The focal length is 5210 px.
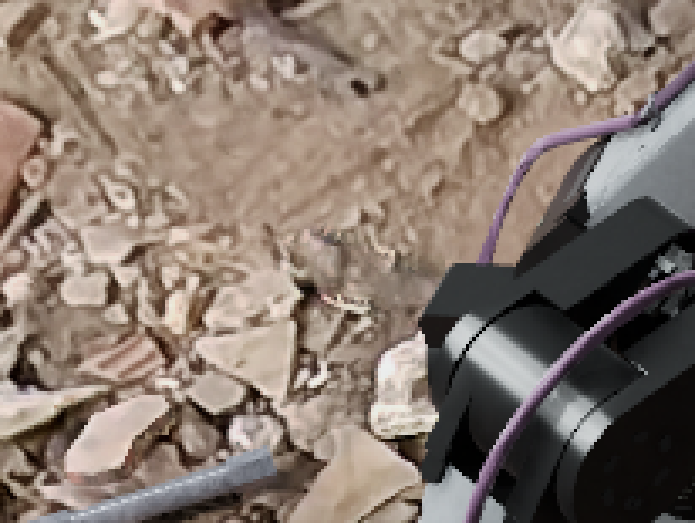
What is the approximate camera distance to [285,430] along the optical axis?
267.1 cm

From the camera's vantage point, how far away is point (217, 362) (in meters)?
2.715

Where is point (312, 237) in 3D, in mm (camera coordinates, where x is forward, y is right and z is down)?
(2767, -19, -13)

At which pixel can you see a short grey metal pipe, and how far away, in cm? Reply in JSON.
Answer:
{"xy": [220, 480], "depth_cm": 262.6}

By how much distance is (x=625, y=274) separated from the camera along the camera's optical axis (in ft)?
6.793

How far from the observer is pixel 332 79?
2838mm

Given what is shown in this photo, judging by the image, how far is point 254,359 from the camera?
2.712 meters

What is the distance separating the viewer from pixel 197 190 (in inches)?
110.63

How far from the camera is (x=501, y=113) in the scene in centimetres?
280.5

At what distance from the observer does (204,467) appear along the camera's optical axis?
2.660 metres

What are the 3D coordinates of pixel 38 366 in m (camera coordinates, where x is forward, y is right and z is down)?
(2.730, -0.161, 0.055)
